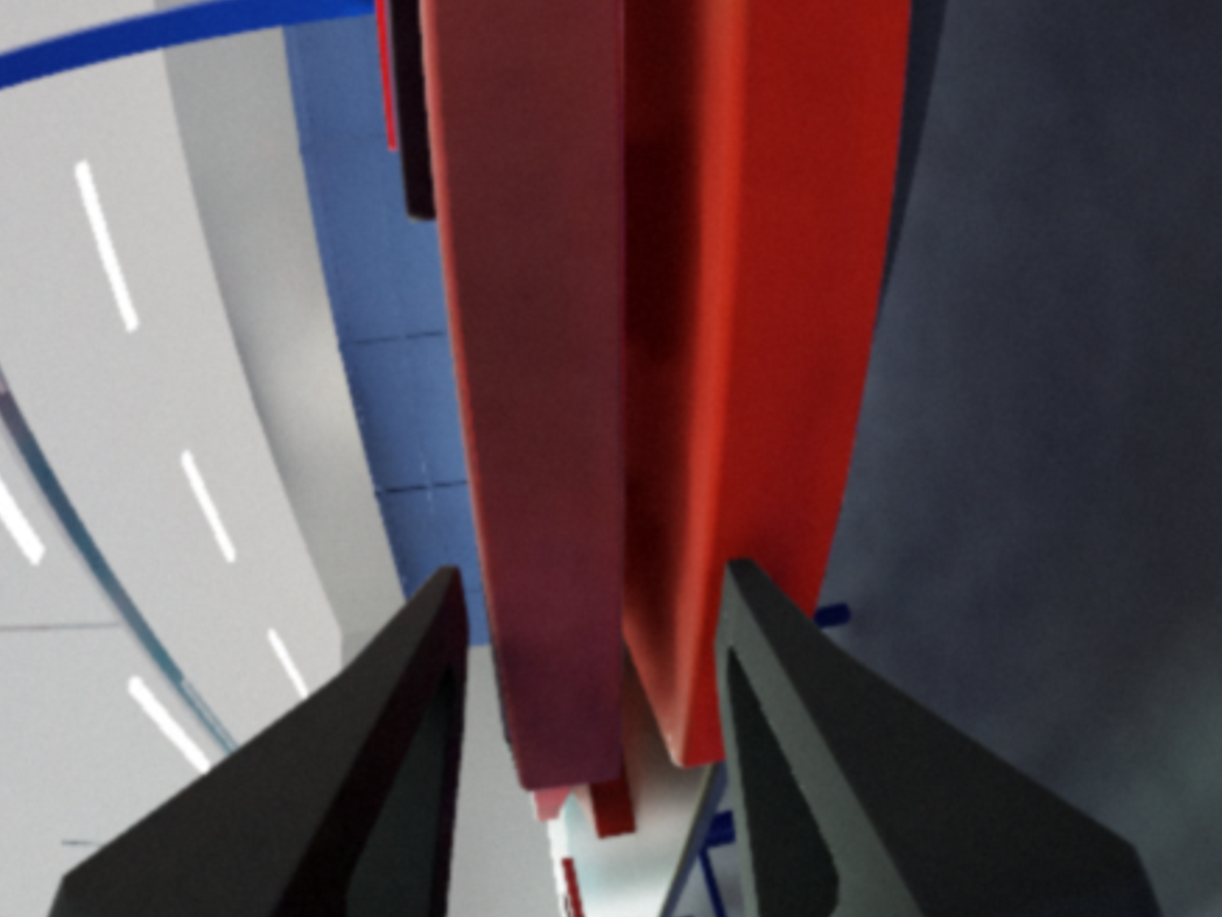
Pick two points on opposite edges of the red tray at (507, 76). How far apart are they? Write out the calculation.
Physical span ≈ 2.0 cm
Edge pixels: (442, 263), (623, 260)
Span in the image = sqrt((623 - 442)^2 + (263 - 260)^2) = 181 px
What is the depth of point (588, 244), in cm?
8.4
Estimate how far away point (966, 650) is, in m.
1.35
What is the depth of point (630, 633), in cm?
17.2
